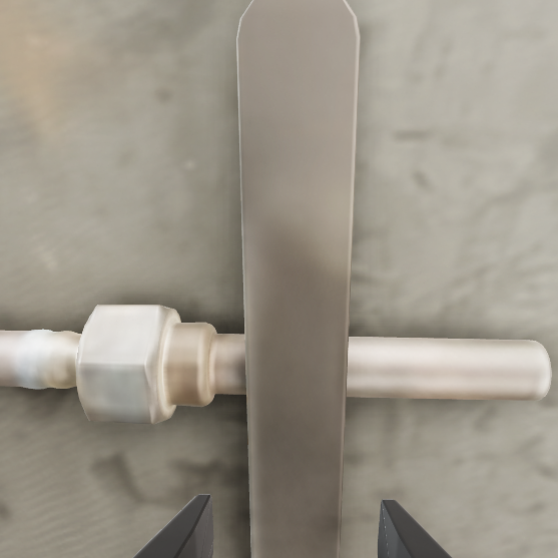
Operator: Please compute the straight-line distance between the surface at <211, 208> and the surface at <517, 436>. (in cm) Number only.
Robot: 9.4
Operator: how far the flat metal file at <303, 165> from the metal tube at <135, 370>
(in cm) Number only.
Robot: 5.0
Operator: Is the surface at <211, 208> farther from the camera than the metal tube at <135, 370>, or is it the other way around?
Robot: surface at <211, 208>
